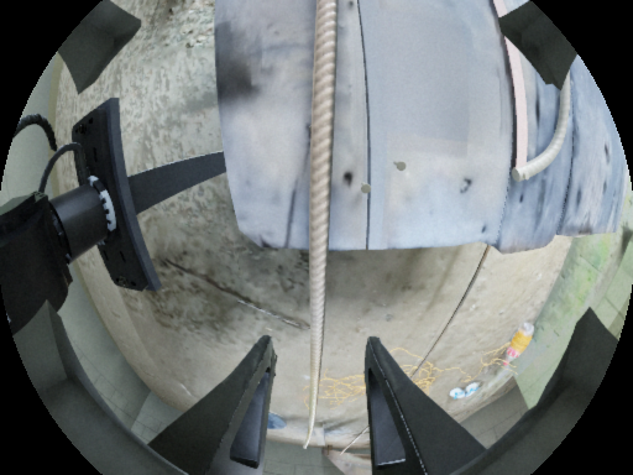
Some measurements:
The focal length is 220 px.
[request] Is the camera more than 3 in away from the long ribbed rod at <322, 178>?
a: Yes
b: No
[reply] a
[request] hey which is further back, the plastic bottle at <518, 343> or the spot at <200, 31>
a: the spot at <200, 31>
b: the plastic bottle at <518, 343>
[reply] b
[request] The plastic bottle at <518, 343> and the long ribbed rod at <322, 178>: distance?
a: 29 in
b: 120 in
c: 59 in
d: 14 in
[reply] c
[request] In this image, is the spot at <498, 115> over 8.7 in away from the camera?
a: Yes
b: No
[reply] b
